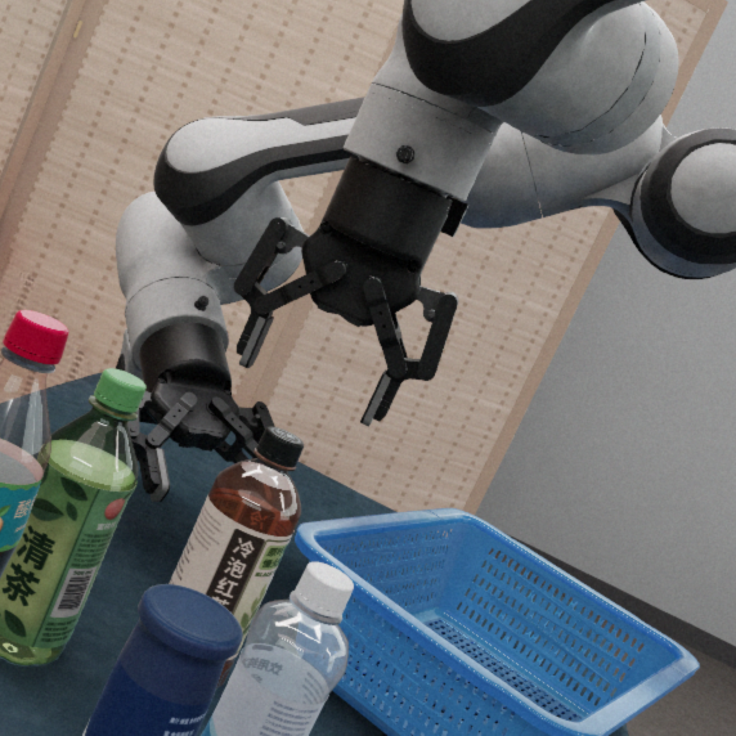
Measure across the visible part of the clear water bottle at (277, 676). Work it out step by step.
Actual size ~ 5.5 cm
Opposite edges: (238, 659), (327, 698)
Size in pixels = sqrt((327 - 238)**2 + (698 - 659)**2) = 97 px
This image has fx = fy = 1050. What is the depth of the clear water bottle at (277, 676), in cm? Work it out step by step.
Depth = focal length * actual size / size in pixels = 1050 * 5.5 / 97 = 59.5 cm
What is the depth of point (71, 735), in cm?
64.3
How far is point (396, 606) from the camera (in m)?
0.77
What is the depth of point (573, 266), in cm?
191.2
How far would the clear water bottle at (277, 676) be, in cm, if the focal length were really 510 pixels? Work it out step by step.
Depth = focal length * actual size / size in pixels = 510 * 5.5 / 97 = 28.9 cm
